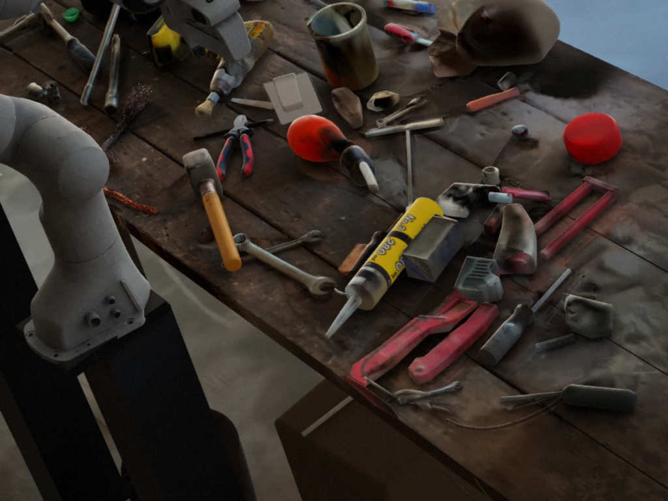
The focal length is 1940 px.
In this picture, how far from the camera is the metal extension bar at column 111, row 102 (meters)? A rough figure will do. Return JSON. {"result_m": 3.7}
What is the distance between the camera and the cup at column 351, row 31 (meters)? A rough figure will do. Return JSON. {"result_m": 3.5}
does the yellow handled grey hammer at column 203, row 166 sit closer to the lens than the spot at pixel column 243, row 456 does
Return JSON. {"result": true}
For this photo, is the spot at pixel column 481, row 11 or the spot at pixel column 526, row 321 closer to the camera? Return JSON. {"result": "spot at pixel column 526, row 321"}
Say whether the spot at pixel column 501, row 255 sits closer to the lens than the spot at pixel column 132, row 14 does. Return JSON. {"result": true}
which of the spot at pixel column 119, row 318 and the spot at pixel column 38, row 392 does the camera see from farther away
Return JSON. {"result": "spot at pixel column 38, row 392"}
